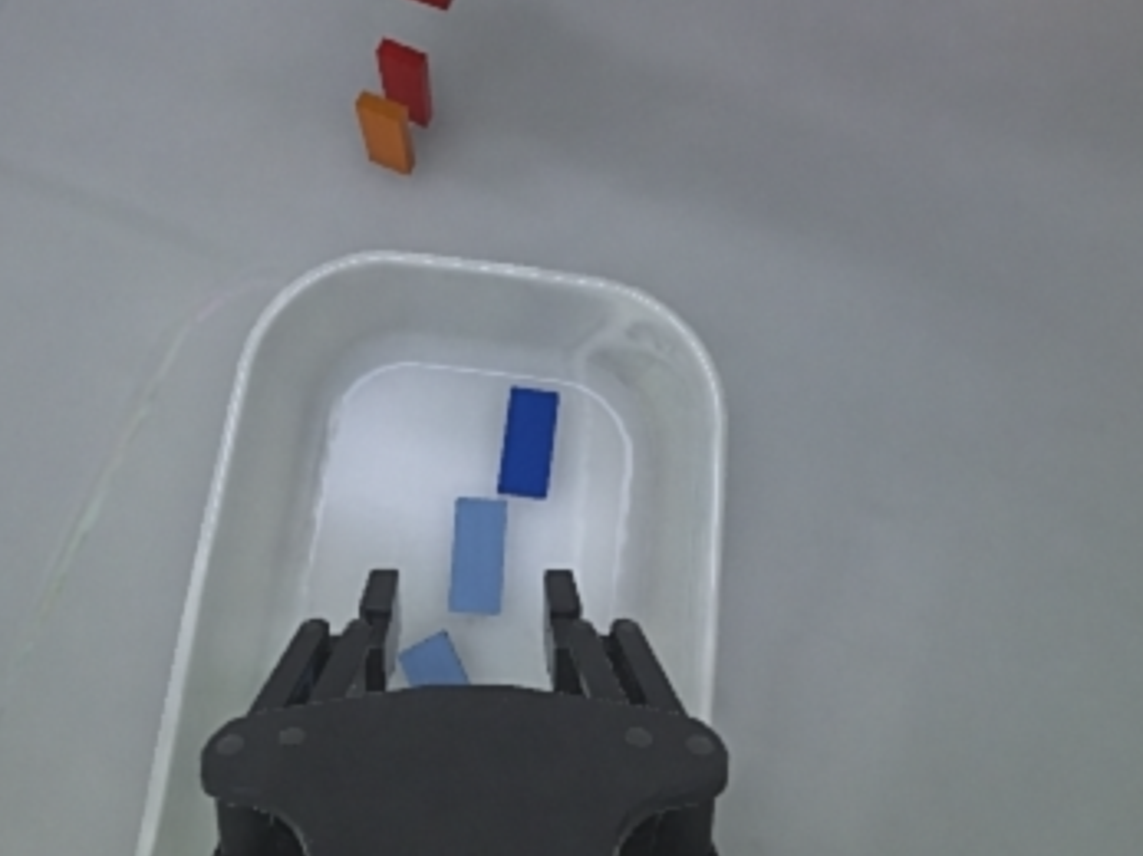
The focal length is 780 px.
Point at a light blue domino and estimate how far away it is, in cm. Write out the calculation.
Pixel: (466, 548)
Opposite edges: (474, 612), (482, 497)
Apparent span = √((482 − 474)² + (612 − 497)²) = 115 px
Real span ≈ 4.3 cm
Distance from the camera = focal length × real span / apparent span = 780 × 4.3 / 115 = 29.2 cm
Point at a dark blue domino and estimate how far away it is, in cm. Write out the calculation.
Pixel: (525, 475)
Opposite edges: (521, 497), (535, 389)
Apparent span = √((535 − 521)² + (497 − 389)²) = 109 px
Real span ≈ 4.3 cm
Distance from the camera = focal length × real span / apparent span = 780 × 4.3 / 109 = 30.8 cm
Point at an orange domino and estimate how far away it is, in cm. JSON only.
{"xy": [390, 120], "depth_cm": 30.1}
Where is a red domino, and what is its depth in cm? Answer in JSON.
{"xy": [406, 74], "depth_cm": 31.2}
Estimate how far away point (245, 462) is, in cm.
25.9
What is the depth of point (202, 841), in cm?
25.1
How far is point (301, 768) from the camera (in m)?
0.127
